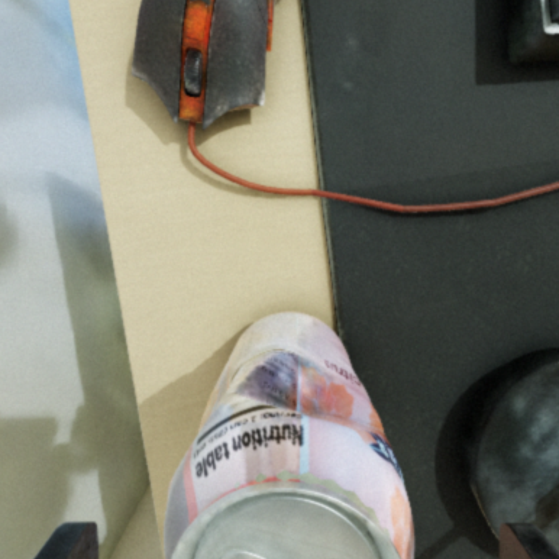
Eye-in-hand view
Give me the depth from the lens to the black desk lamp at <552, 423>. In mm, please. Around 176 millimeters.
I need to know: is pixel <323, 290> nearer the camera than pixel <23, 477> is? yes
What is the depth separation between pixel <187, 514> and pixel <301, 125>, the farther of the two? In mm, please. Estimated 88 millimeters.
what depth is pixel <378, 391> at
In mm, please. 197 millimeters, roughly.
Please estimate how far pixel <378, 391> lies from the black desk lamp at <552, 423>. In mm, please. Best guess: 85 millimeters.
